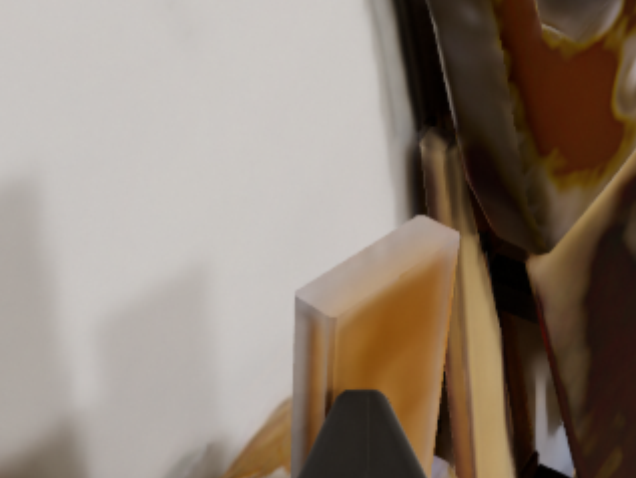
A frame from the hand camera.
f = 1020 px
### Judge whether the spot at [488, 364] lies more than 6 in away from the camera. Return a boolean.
True

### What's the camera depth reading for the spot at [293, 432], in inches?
4.6 in

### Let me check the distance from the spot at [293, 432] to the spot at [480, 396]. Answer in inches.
6.2 in

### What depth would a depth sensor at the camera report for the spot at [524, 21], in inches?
7.1 in

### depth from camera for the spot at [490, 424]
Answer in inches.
10.9 in

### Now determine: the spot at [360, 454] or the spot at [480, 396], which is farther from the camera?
The spot at [480, 396]

